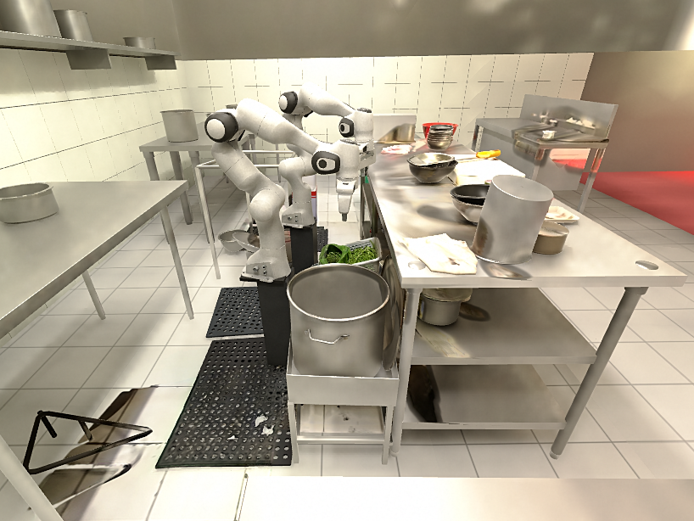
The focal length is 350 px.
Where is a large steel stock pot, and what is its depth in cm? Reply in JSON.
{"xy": [344, 309], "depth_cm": 146.5}
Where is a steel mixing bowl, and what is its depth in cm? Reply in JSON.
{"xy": [422, 174], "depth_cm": 165.0}
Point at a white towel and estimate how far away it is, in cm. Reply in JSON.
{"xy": [455, 252], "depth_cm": 101.7}
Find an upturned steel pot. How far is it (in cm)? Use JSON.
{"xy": [504, 201], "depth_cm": 92.3}
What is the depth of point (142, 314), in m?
2.252
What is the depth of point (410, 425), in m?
1.316
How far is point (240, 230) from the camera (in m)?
3.024
